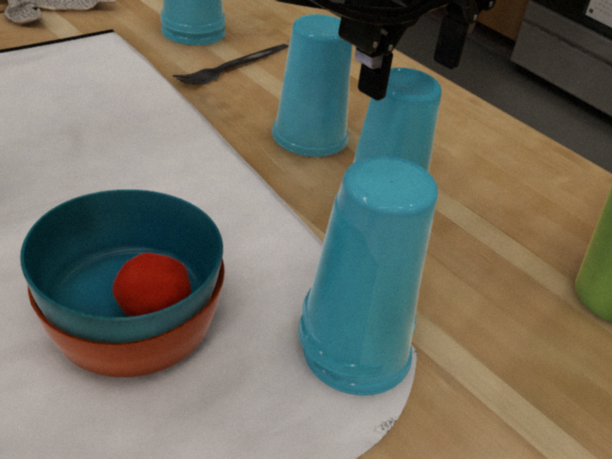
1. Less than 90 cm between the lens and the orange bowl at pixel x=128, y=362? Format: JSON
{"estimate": true}
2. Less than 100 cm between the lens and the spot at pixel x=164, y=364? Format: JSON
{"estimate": true}
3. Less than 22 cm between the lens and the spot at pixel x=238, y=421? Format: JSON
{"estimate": false}
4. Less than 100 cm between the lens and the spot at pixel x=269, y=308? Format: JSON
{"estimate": true}
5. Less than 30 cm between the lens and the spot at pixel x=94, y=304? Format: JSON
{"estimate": false}
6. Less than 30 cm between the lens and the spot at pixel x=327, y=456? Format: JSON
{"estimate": false}
